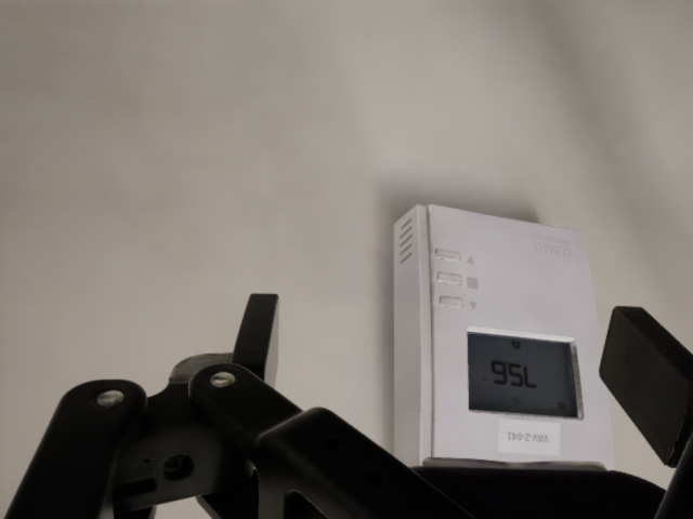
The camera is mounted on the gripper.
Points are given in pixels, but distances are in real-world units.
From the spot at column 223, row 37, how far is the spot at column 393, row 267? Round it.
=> 13 centimetres
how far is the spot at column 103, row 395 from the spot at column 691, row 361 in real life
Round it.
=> 12 centimetres
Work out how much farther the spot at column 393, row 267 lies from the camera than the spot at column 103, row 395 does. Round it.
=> 16 centimetres
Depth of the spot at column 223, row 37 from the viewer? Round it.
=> 29 centimetres
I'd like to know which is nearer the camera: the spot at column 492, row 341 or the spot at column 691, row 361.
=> the spot at column 691, row 361
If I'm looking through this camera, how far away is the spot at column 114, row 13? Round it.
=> 27 centimetres
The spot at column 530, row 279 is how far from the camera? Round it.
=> 26 centimetres
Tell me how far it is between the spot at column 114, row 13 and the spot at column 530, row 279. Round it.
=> 22 centimetres
